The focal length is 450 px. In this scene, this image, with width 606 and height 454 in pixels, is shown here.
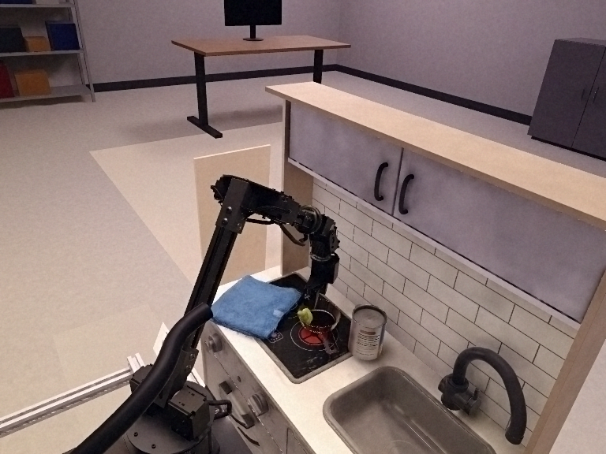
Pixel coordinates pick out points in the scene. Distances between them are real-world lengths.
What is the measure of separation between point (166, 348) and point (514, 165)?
44.8 cm

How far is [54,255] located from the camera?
2289mm

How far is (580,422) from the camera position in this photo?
1543 mm

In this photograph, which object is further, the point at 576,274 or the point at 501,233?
the point at 501,233

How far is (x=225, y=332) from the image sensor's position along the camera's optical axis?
2.899 ft

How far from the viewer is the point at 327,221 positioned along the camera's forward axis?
2.525ft

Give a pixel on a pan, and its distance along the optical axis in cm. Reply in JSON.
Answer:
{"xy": [320, 316], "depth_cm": 92.6}

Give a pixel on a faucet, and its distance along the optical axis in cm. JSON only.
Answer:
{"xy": [511, 435], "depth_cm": 61.7}

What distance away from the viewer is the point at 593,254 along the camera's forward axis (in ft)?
1.54

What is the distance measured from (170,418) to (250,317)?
370 millimetres

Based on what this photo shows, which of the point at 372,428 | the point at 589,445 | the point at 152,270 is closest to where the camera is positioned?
the point at 372,428

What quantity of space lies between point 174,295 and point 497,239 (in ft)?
5.67

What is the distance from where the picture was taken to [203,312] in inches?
11.47

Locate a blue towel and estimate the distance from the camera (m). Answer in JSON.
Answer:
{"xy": [238, 314], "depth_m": 0.911}

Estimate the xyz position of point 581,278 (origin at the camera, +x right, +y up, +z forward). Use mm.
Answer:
(301, -56, 486)

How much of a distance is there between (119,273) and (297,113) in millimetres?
1650

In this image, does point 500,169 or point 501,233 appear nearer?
point 500,169

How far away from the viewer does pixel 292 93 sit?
0.81 metres

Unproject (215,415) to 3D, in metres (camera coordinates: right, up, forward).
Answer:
(-0.110, -0.239, 0.569)

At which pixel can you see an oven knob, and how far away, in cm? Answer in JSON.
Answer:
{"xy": [256, 400], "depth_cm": 79.9}

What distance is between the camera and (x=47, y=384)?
5.215 ft
